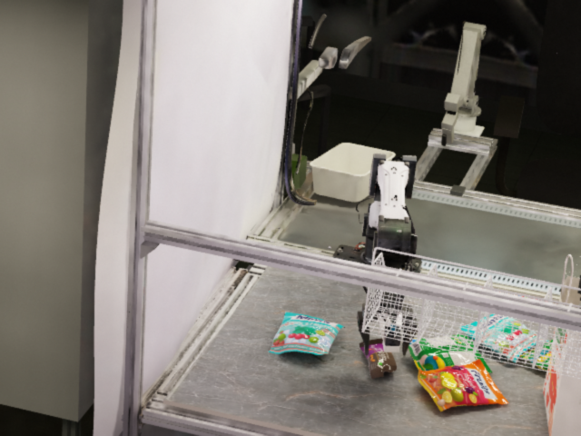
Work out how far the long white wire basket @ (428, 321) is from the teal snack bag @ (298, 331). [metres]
I get 0.55 m.

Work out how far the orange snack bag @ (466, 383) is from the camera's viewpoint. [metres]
Its depth is about 3.79 m.

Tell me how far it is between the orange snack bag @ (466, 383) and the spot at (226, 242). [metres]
It's about 0.64 m.

